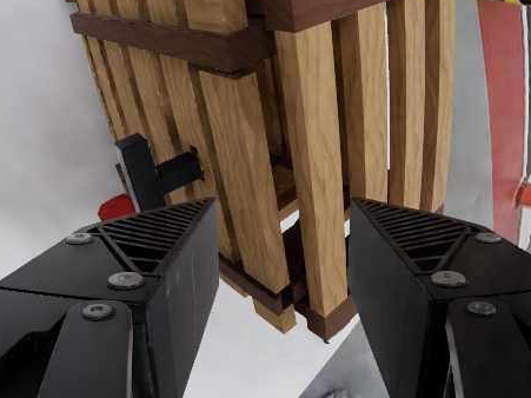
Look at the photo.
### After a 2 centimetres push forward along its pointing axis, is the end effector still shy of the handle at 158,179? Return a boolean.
True

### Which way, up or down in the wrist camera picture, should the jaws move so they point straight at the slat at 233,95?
Up

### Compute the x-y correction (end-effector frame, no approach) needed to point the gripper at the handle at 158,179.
Left 5.1 centimetres and up 0.9 centimetres

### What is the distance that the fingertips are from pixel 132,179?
7.8 centimetres

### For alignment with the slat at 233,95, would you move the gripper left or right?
Left

